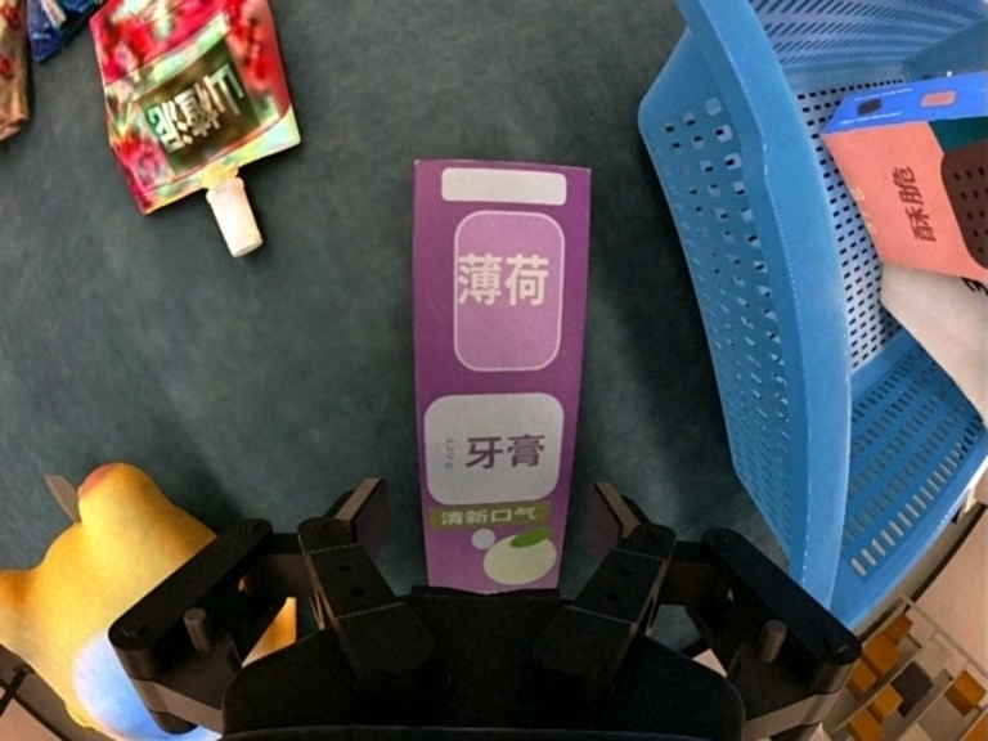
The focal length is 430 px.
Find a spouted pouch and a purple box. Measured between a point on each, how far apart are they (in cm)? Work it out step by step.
Spouted pouch: at (176, 134), depth ~ 11.0 cm
Purple box: at (508, 297), depth ~ 13.0 cm
Offset across the image ~ 13.8 cm
Depth offset = 13.0 - 11.0 = 2.0 cm
Straight-line distance = sqrt(offset across the image**2 + depth offset**2) = sqrt(13.8**2 + 2.0**2) = 13.9 cm
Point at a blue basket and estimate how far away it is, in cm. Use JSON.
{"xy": [772, 160], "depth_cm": 5.7}
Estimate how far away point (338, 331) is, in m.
0.160
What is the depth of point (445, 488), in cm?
14.6
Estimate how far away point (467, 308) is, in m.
0.129
